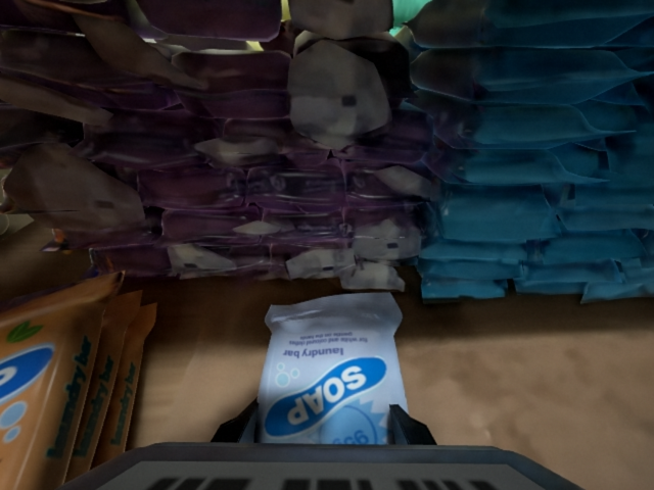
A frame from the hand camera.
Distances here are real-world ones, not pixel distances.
> What's the distance between pixel (x=159, y=444) and pixel (x=252, y=253)?
Roughly 204 mm.
> What's the distance between pixel (x=58, y=160) and pixel (x=569, y=123)?
Roughly 330 mm.
> What's the distance between pixel (x=154, y=83) and pixel (x=584, y=297)?
Roughly 411 mm.
> Pixel (x=252, y=253) — depth?
Roughly 215 mm.
> depth of pixel (x=510, y=30)
Roughly 105 mm.
> I want to know how far pixel (x=159, y=444) is from the camera.
Roughly 20 mm.
> Report the depth value at pixel (x=154, y=83).
Roughly 129 mm.
> depth of pixel (x=58, y=160)
Roughly 141 mm.
